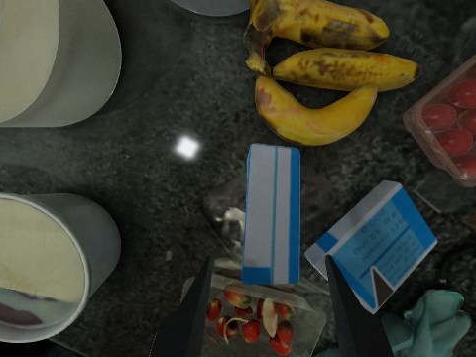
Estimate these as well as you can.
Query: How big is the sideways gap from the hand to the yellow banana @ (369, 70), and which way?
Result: right by 8.8 centimeters
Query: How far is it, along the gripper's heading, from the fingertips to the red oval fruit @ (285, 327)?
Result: approx. 2.8 centimeters
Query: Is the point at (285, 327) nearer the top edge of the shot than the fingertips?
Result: no
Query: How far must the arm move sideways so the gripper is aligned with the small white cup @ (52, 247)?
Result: left by 18.3 centimeters
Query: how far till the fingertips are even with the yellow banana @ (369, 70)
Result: approx. 14.1 centimeters
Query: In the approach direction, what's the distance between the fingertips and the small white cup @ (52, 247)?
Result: approx. 4.5 centimeters
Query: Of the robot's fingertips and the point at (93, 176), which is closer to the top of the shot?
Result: the point at (93, 176)
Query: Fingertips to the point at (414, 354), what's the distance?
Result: approx. 24.8 centimeters
